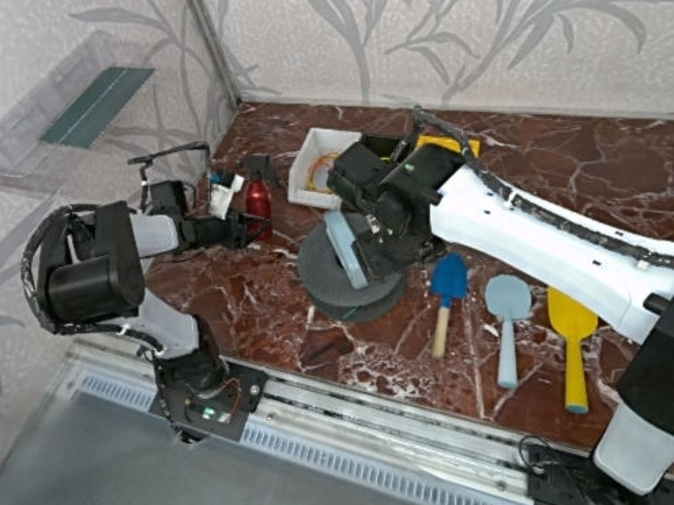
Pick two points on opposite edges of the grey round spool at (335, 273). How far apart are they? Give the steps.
True size ~ 19.9 cm
Edge pixels: (298, 251), (391, 308)
Size in the image = sqrt((391 - 298)**2 + (308 - 251)**2) = 109 px
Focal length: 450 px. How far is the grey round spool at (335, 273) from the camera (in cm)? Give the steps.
Distance from the camera = focal length * true size / size in the image = 450 * 19.9 / 109 = 82.2 cm
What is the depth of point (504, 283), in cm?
80.2
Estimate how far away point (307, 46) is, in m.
1.138
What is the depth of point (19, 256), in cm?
78.2
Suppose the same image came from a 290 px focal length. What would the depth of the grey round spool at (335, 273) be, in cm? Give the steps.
Distance from the camera = focal length * true size / size in the image = 290 * 19.9 / 109 = 52.9 cm
